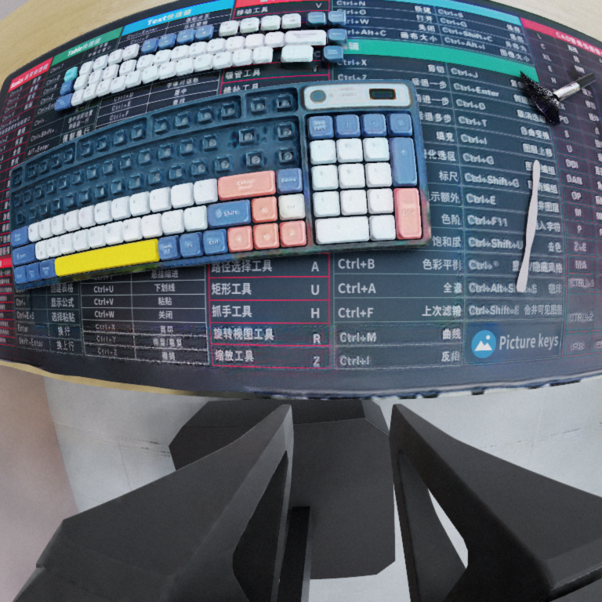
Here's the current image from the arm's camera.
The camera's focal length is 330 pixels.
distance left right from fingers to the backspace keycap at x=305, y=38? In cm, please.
left: 2.6
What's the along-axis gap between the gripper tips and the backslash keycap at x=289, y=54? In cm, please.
19.2
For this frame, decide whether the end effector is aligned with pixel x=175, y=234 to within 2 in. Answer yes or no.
No.
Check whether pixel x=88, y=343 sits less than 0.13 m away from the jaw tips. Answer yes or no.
No.
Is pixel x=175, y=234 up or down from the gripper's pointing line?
up
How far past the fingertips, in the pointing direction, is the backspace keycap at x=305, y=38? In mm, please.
197
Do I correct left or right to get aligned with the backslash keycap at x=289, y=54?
left
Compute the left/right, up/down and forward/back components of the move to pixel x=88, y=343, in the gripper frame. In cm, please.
left: 22.8, down: 4.9 and forward: 13.9
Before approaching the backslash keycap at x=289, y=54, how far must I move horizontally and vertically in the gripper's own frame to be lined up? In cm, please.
left: 3.9 and up: 19.2
